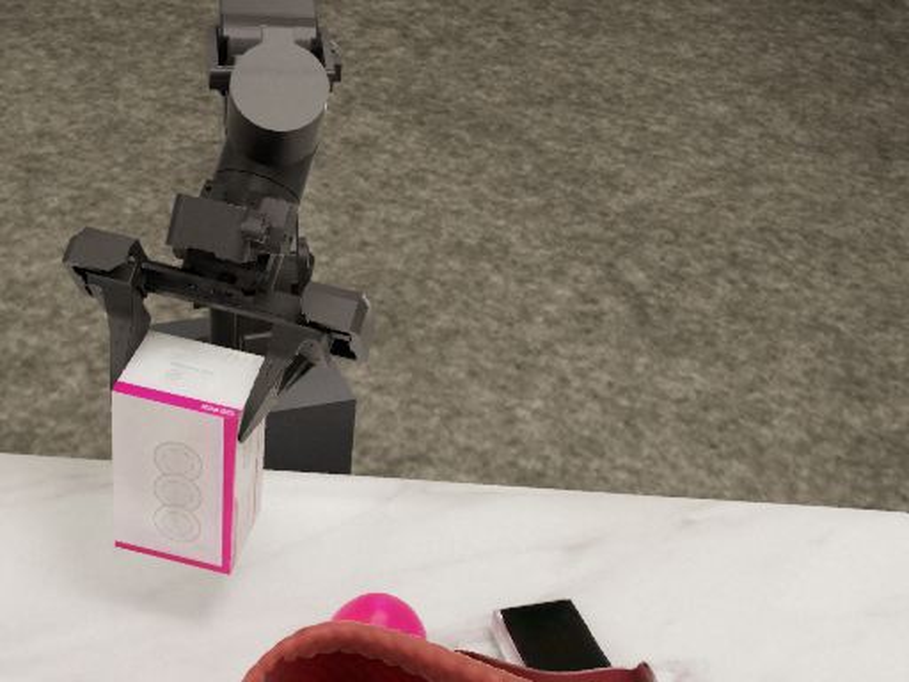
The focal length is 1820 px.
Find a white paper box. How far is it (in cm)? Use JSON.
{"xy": [208, 517], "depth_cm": 111.3}
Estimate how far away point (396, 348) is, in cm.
277.5
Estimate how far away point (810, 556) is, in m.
1.296
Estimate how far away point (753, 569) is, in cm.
127.9
